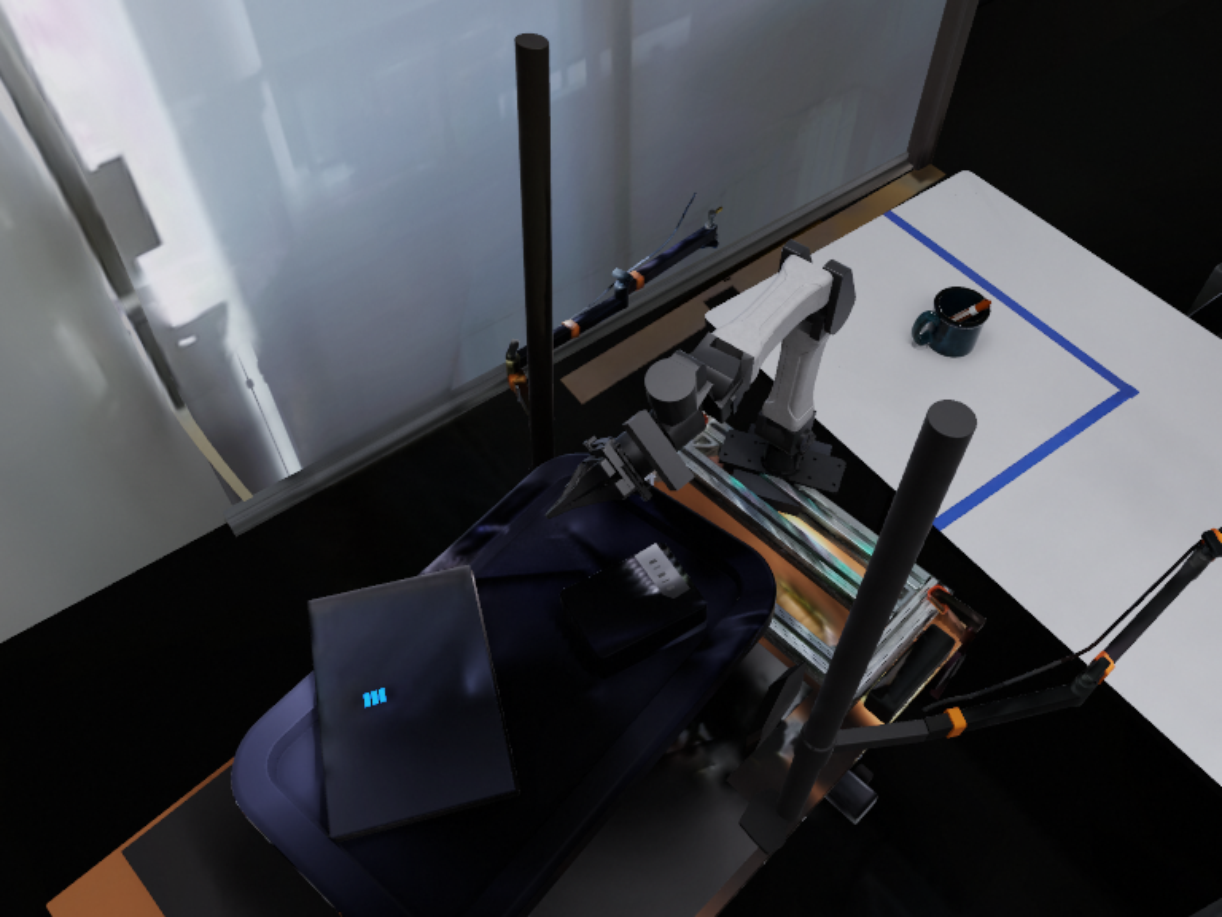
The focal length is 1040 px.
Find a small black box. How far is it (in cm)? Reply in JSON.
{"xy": [618, 605], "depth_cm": 129.7}
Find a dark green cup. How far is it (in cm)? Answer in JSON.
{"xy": [960, 344], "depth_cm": 194.2}
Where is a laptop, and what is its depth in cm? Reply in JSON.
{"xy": [424, 726], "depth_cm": 123.1}
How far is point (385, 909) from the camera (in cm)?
111.1
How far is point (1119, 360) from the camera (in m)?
1.971
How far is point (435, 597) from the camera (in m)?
1.332
